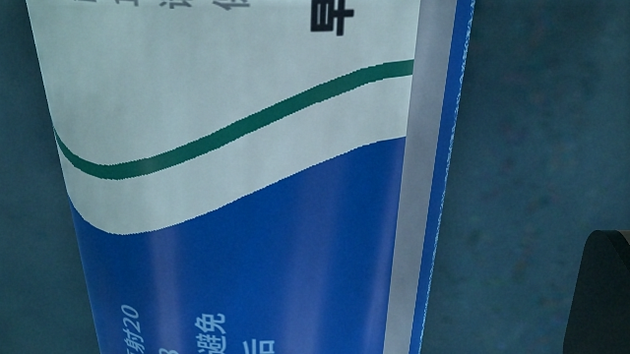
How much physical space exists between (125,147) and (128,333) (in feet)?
0.075

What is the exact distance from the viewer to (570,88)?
99mm

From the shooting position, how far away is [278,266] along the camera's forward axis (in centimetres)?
7.6

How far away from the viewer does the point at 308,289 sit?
7.7 centimetres

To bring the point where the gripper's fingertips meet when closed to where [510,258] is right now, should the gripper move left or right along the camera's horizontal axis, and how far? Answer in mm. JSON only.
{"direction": "right", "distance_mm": 35}

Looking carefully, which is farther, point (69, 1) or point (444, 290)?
point (444, 290)

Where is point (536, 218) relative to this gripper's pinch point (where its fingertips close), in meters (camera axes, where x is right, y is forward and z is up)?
(0.038, 0.027, 0.007)

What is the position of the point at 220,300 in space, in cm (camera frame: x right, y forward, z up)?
(-1.0, 7.8, -1.3)

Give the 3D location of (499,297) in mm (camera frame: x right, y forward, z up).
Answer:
(29, 116, -19)

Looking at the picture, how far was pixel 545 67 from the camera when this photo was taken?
0.097m

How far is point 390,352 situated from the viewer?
85mm

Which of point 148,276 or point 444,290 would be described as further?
point 444,290

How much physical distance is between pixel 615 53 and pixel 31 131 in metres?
0.078

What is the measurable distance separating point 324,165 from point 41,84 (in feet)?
0.149

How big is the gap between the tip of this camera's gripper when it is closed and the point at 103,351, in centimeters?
2.3

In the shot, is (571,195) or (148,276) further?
(571,195)

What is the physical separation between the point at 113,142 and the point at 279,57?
1.9 cm

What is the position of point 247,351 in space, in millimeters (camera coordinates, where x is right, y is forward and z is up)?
(-7, 80, -19)

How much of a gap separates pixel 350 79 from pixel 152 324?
3.5cm

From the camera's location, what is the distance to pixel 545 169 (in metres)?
0.105

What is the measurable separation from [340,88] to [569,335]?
39mm

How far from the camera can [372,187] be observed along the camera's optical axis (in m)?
0.075

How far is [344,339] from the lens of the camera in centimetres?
8.1

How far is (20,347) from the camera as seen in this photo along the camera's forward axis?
12.1 cm
